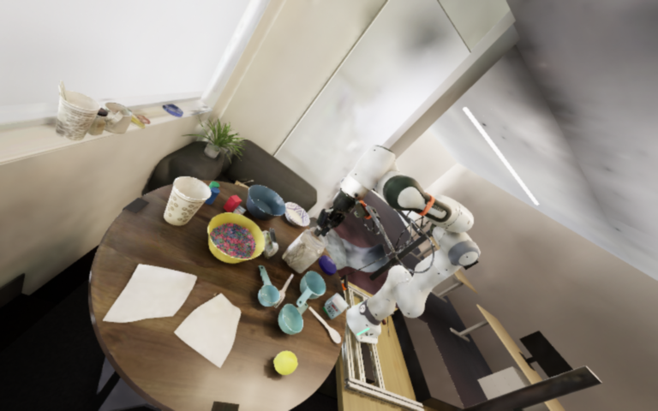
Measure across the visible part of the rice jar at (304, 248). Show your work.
True size ~ 10.8 cm
Edge pixels: (295, 239), (316, 260)
Apparent size = sqrt((316 - 295)**2 + (260 - 239)**2) = 30 px
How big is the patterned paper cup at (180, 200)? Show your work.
True size ~ 13.9 cm
Edge pixels: (165, 219), (199, 179)
Apparent size = sqrt((199 - 165)**2 + (219 - 179)**2) = 52 px
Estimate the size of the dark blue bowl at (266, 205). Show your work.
True size ~ 16.4 cm
Edge pixels: (248, 188), (277, 217)
Apparent size = sqrt((277 - 248)**2 + (217 - 188)**2) = 41 px
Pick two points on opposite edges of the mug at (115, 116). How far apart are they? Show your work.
True size ~ 13.4 cm
Edge pixels: (112, 133), (119, 103)
Apparent size = sqrt((119 - 112)**2 + (133 - 103)**2) = 31 px
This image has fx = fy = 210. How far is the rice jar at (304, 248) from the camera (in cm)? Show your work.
Distance = focal length * true size / apparent size = 210 * 10.8 / 30 = 75.6 cm
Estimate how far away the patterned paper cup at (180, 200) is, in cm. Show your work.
Distance = focal length * true size / apparent size = 210 * 13.9 / 52 = 56.1 cm
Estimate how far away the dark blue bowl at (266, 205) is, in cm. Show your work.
Distance = focal length * true size / apparent size = 210 * 16.4 / 41 = 84.0 cm
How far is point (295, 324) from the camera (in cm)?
60.6
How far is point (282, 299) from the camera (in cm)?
63.3
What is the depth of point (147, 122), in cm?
105.2
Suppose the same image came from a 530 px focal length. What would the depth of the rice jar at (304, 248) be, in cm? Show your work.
Distance = focal length * true size / apparent size = 530 * 10.8 / 30 = 190.8 cm
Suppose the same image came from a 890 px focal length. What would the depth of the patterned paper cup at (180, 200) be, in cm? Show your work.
Distance = focal length * true size / apparent size = 890 * 13.9 / 52 = 237.9 cm
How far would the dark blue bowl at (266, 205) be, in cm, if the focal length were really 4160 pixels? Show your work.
Distance = focal length * true size / apparent size = 4160 * 16.4 / 41 = 1664.0 cm
